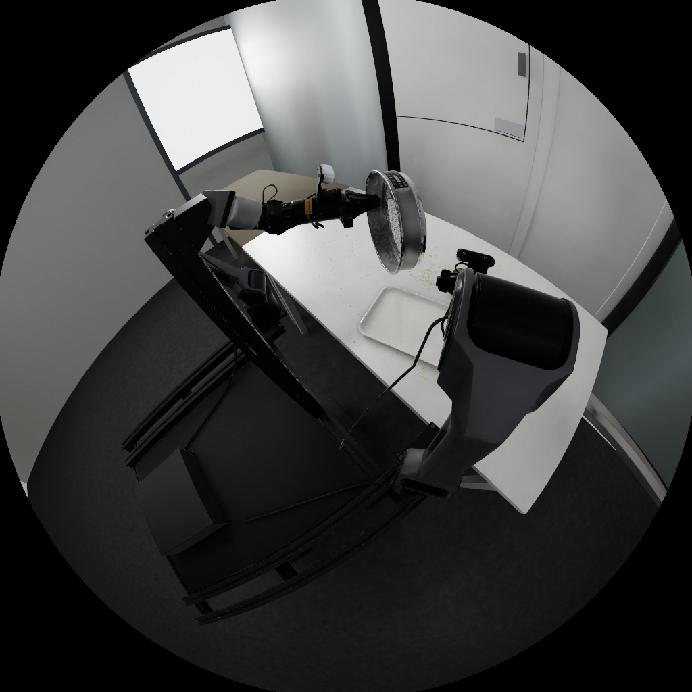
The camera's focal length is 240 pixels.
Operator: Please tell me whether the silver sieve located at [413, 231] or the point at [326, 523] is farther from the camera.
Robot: the point at [326, 523]
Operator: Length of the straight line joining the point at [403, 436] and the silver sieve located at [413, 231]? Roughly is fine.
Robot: around 109 centimetres
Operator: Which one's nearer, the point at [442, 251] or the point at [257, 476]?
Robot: the point at [257, 476]
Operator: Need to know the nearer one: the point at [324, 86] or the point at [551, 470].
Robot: the point at [551, 470]
